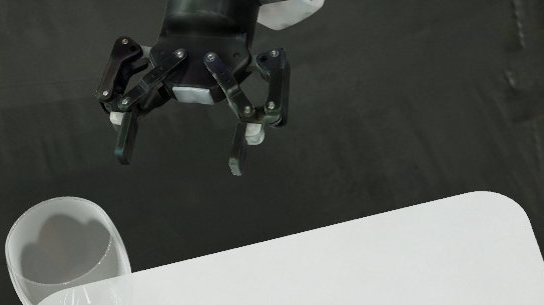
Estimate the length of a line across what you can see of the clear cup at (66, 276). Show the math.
Physical size ≈ 8.7 cm
Edge pixels: (20, 299), (125, 247)
Size in the image = √((125 - 20)² + (299 - 247)²) = 117 px
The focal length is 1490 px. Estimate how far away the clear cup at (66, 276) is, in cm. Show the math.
Distance = focal length × physical size / size in the image = 1490 × 8.7 / 117 = 110.8 cm
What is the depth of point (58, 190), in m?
2.085
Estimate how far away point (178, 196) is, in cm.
205.5
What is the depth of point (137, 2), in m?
2.290
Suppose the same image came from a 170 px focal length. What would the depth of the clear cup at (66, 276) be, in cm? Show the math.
Distance = focal length × physical size / size in the image = 170 × 8.7 / 117 = 12.6 cm
